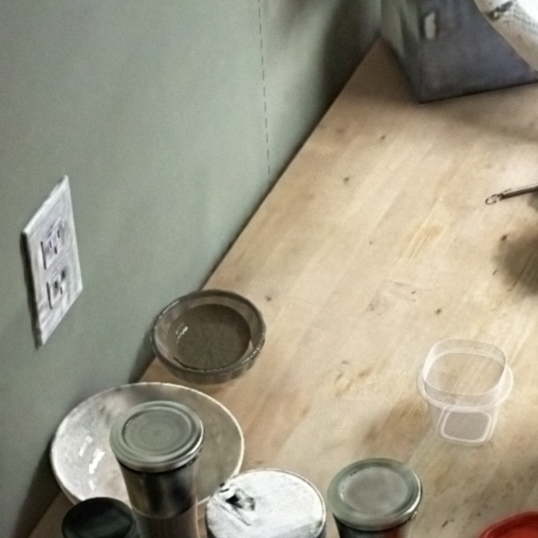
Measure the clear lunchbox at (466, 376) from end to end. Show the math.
Actual size: about 8.2 cm
Edges: (440, 439), (481, 341)
Size in pixels = sqrt((481 - 440)^2 + (439 - 341)^2) = 106 px
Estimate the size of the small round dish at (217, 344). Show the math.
Actual size: about 9.1 cm
Edges: (151, 336), (264, 336)
Size in pixels = 264 - 151 = 113 px
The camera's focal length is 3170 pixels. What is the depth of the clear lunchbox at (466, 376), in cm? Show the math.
Distance from the camera = focal length * actual size / size in pixels = 3170 * 8.2 / 106 = 245.2 cm
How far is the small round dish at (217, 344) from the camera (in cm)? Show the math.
Distance from the camera = focal length * actual size / size in pixels = 3170 * 9.1 / 113 = 255.3 cm
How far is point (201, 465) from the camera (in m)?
2.439
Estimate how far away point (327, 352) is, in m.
2.550
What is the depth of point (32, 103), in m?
2.235
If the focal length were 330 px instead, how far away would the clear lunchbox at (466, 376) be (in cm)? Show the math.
Distance from the camera = focal length * actual size / size in pixels = 330 * 8.2 / 106 = 25.5 cm
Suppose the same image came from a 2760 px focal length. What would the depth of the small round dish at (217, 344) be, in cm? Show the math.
Distance from the camera = focal length * actual size / size in pixels = 2760 * 9.1 / 113 = 222.3 cm
